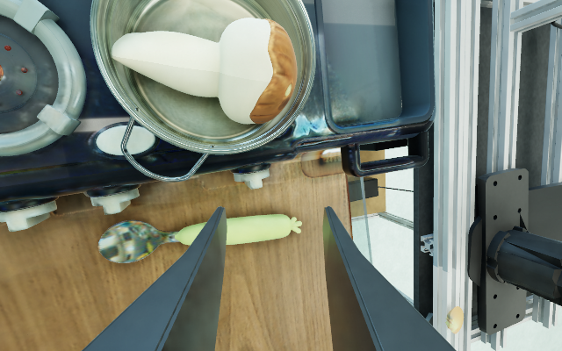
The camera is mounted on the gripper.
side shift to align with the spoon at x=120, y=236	11.5 cm to the left
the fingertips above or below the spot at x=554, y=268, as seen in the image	above
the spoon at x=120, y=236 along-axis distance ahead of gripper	5.9 cm
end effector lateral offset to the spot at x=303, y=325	2.4 cm to the right
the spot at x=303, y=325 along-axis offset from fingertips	7.0 cm
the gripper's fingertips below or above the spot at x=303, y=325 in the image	above
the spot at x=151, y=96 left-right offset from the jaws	6.7 cm to the left
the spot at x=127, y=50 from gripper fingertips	9.6 cm
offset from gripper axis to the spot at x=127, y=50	6.3 cm to the left; 6.4 cm up
